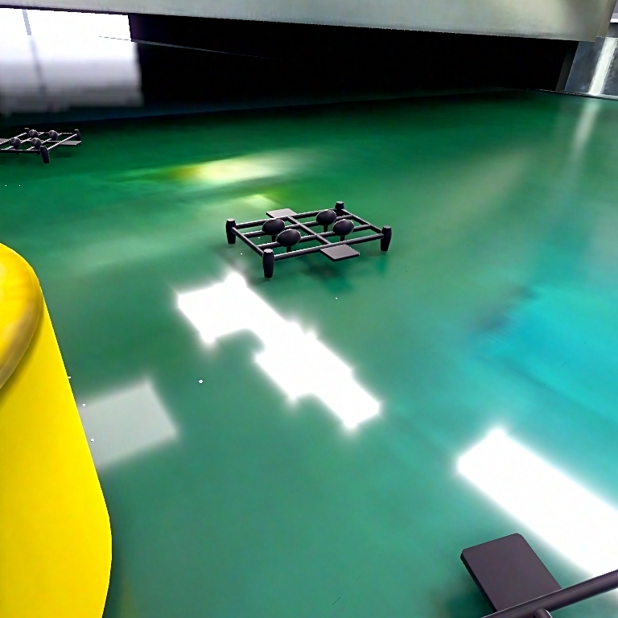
the spot at pixel (x=596, y=435) camera depth (mm): 122
sensor-to-spot at pixel (x=354, y=50) distance (mm): 1219
farther of the spot at pixel (x=45, y=129) and the spot at pixel (x=154, y=484): spot at pixel (x=45, y=129)
the spot at pixel (x=213, y=205) z distance from camera (mm): 265
range to the spot at pixel (x=587, y=303) (mm): 182
dist the spot at pixel (x=354, y=50) to the spot at pixel (x=587, y=303) (mm): 1235
the spot at pixel (x=294, y=153) distance to camera (mm): 383
